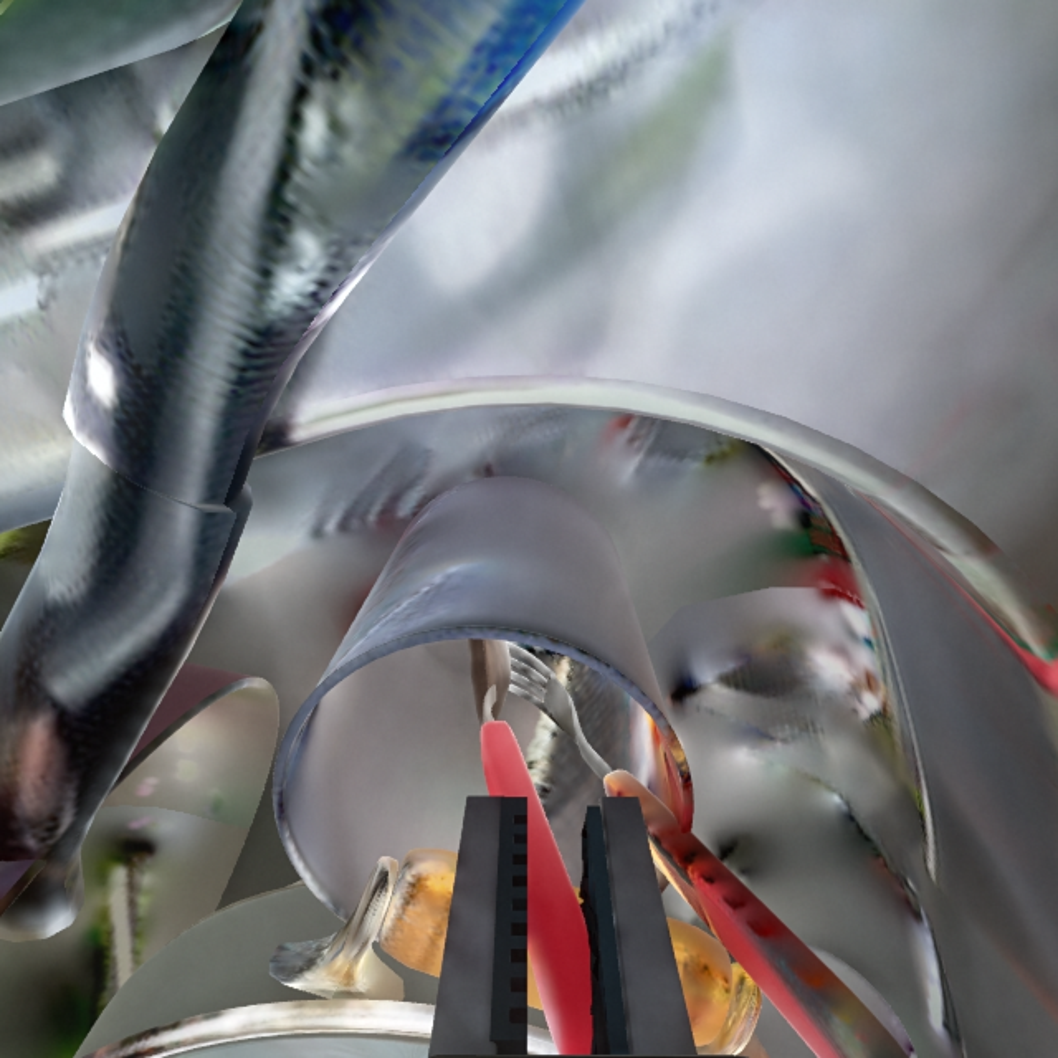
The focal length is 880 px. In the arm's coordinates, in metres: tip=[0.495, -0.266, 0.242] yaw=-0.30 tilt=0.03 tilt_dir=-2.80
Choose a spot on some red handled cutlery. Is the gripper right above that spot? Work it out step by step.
Red handled cutlery: at (728, 908)
Going straight down, the gripper lands at: (552, 509)
Error right in the image ≈ 0.033 m
Error up in the image ≈ -0.031 m
Image right, in the arm's axes = (cos(yaw), sin(yaw)) = (cos(-0.30), sin(-0.30)) = (0.955, -0.296)
Image up, in the arm's axes = (-sin(yaw), cos(yaw)) = (0.296, 0.955)
Move = error right × image right + error up × image up = 0.033 × (0.955, -0.296) + (-0.031) × (0.296, 0.955) = (0.022, -0.039) m
Target = tip + move = (0.495, -0.266) + (0.022, -0.039) = (0.517, -0.305) m
Distance to move = √(0.022² + (-0.039)²) = 0.045 m
Lined up (within 0.02 m)? 0.045 ≥ 0.02, so no
